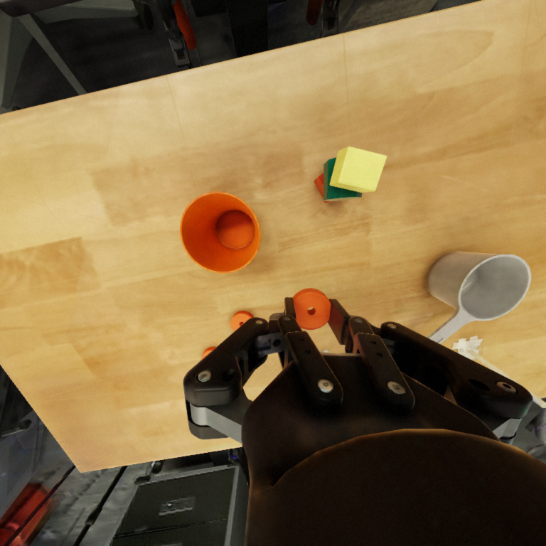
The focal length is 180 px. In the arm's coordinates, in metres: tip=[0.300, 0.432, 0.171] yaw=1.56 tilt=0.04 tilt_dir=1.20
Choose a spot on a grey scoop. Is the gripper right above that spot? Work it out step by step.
Grey scoop: pixel (482, 300)
Spot straight below the gripper: (293, 273)
Error right in the picture ≈ 0.264 m
Error up in the picture ≈ -0.026 m
Picture right, in the arm's axes = (cos(yaw), sin(yaw)) = (cos(1.56), sin(1.56)) = (0.011, 1.000)
Picture up, in the arm's axes = (-sin(yaw), cos(yaw)) = (-1.000, 0.011)
Move = error right × picture right + error up × picture up = 0.264 × (0.011, 1.000) + (-0.026) × (-1.000, 0.011) = (0.029, 0.264) m
New position = tip + move = (0.300, 0.432) + (0.029, 0.264) = (0.329, 0.696) m
Distance to move = √(0.029² + 0.264²) = 0.266 m
Lined up (within 0.02 m)? 0.266 ≥ 0.02, so no
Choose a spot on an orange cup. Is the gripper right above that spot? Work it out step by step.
Orange cup: pixel (220, 243)
Spot straight below the gripper: (293, 273)
Error right in the picture ≈ -0.104 m
Error up in the picture ≈ 0.043 m
Picture right, in the arm's axes = (cos(yaw), sin(yaw)) = (cos(1.56), sin(1.56)) = (0.011, 1.000)
Picture up, in the arm's axes = (-sin(yaw), cos(yaw)) = (-1.000, 0.011)
Move = error right × picture right + error up × picture up = -0.104 × (0.011, 1.000) + 0.043 × (-1.000, 0.011) = (-0.044, -0.104) m
New position = tip + move = (0.300, 0.432) + (-0.044, -0.104) = (0.256, 0.328) m
Distance to move = √((-0.044)² + (-0.104)²) = 0.113 m
Lined up (within 0.02 m)? 0.113 ≥ 0.02, so no
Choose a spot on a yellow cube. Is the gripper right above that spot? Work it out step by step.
Yellow cube: pixel (356, 163)
Spot straight below the gripper: (293, 273)
Error right in the picture ≈ 0.034 m
Error up in the picture ≈ 0.122 m
Picture right, in the arm's axes = (cos(yaw), sin(yaw)) = (cos(1.56), sin(1.56)) = (0.011, 1.000)
Picture up, in the arm's axes = (-sin(yaw), cos(yaw)) = (-1.000, 0.011)
Move = error right × picture right + error up × picture up = 0.034 × (0.011, 1.000) + 0.122 × (-1.000, 0.011) = (-0.122, 0.035) m
New position = tip + move = (0.300, 0.432) + (-0.122, 0.035) = (0.178, 0.467) m
Distance to move = √((-0.122)² + 0.035²) = 0.127 m
Lined up (within 0.02 m)? 0.127 ≥ 0.02, so no
